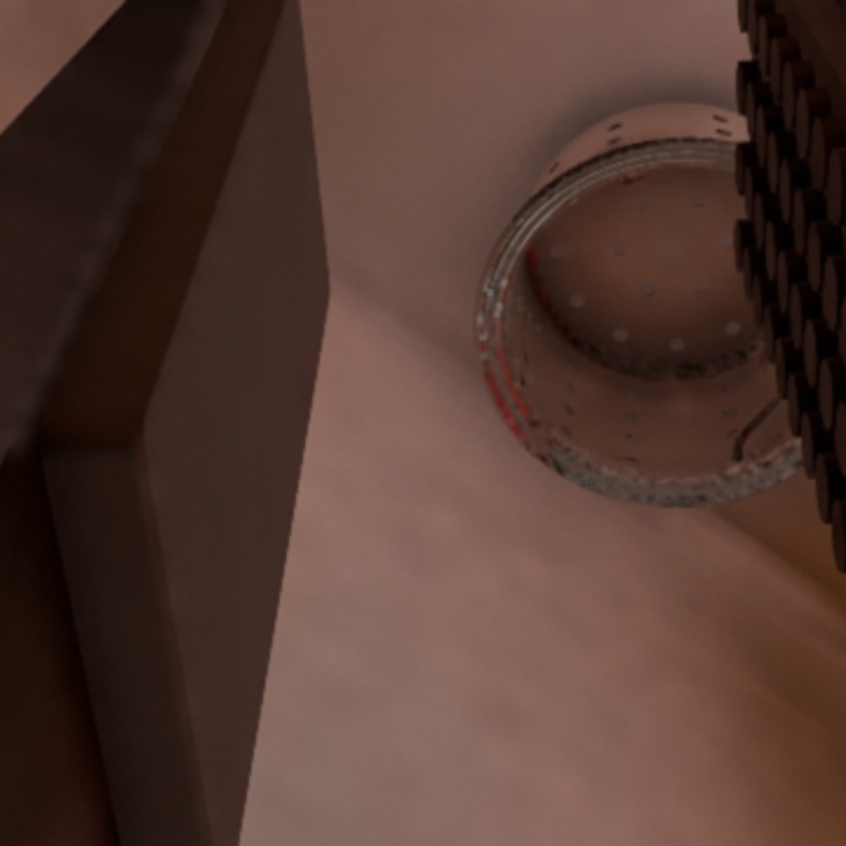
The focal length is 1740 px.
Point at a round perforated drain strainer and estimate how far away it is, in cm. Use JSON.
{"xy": [694, 410], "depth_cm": 36.9}
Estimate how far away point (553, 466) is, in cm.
34.6
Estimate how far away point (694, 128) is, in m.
0.33
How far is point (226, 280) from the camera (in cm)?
6.7
